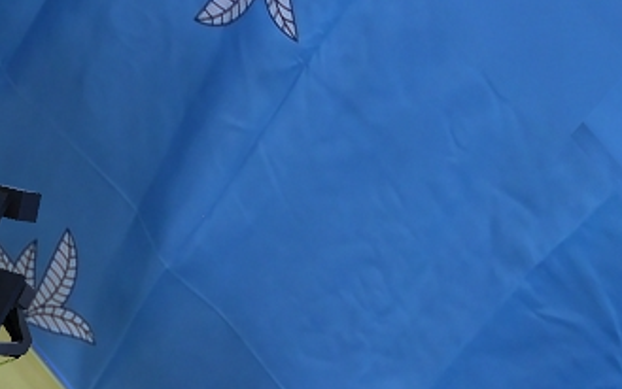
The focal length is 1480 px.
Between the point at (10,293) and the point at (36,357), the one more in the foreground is the point at (10,293).
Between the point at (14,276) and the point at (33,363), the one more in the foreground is the point at (14,276).
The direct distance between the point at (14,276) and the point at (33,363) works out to 0.28 meters.
